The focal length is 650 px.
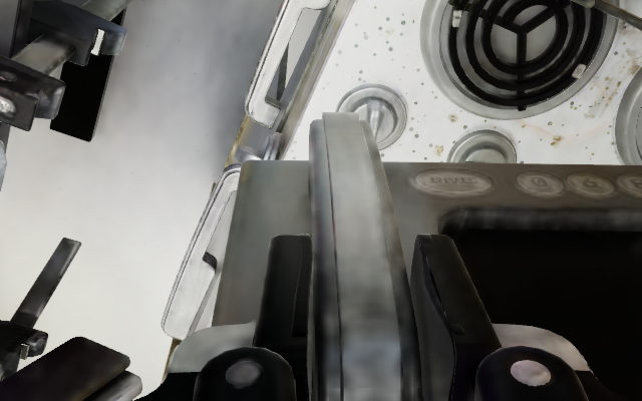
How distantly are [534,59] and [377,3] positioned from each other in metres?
0.116

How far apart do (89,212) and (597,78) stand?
3.123 ft

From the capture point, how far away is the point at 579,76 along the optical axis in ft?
1.474

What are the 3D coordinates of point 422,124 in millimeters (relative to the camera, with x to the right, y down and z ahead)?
(76, -57, 486)

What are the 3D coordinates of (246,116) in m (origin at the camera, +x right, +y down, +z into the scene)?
(-0.122, -0.137, 1.060)

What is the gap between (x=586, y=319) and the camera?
0.166m

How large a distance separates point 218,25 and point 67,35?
695 millimetres

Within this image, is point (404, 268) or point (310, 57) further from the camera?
point (310, 57)

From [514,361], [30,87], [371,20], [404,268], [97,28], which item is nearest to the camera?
[514,361]

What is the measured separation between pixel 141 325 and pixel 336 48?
3.325ft

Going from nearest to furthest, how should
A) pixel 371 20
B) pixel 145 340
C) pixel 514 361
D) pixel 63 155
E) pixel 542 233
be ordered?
pixel 514 361 → pixel 542 233 → pixel 371 20 → pixel 63 155 → pixel 145 340

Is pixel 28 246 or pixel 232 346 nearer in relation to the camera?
pixel 232 346

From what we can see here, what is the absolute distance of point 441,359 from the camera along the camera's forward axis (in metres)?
0.093

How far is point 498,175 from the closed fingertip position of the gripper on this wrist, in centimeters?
10.7

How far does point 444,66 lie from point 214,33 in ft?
2.110

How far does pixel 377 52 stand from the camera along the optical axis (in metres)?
0.457

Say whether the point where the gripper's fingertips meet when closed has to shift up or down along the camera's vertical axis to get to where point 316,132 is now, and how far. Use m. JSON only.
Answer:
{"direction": "up", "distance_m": 0.032}

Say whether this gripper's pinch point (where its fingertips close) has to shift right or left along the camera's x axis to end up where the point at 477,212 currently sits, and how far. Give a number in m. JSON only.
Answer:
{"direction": "right", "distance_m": 0.040}

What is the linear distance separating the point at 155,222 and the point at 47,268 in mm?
632

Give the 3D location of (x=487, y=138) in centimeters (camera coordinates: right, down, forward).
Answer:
(12.5, -4.6, 48.8)

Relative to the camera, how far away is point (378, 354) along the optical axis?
0.103 meters

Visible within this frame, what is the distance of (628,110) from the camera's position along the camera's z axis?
47.4cm

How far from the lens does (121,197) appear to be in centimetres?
116.9

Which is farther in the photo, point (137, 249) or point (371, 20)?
point (137, 249)

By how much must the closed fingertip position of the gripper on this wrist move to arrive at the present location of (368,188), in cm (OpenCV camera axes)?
(0.2, -1.7, 1.5)

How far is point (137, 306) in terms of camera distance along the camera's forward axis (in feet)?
4.258

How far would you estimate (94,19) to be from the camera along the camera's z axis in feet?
1.226
